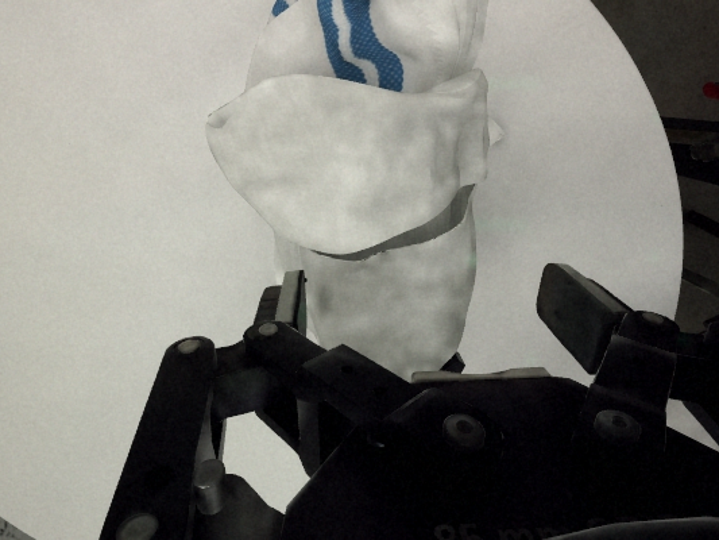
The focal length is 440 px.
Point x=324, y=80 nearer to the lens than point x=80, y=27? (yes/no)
yes
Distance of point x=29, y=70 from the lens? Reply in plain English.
Approximately 36.6 centimetres.
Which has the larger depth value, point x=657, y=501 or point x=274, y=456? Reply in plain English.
Point x=274, y=456, by depth.
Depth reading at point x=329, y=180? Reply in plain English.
Maybe 14.7 centimetres.
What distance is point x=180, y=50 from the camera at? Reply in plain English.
Its depth is about 36.9 centimetres.
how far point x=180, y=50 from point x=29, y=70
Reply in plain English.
13.0 centimetres
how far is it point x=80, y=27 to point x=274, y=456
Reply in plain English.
~49.5 centimetres
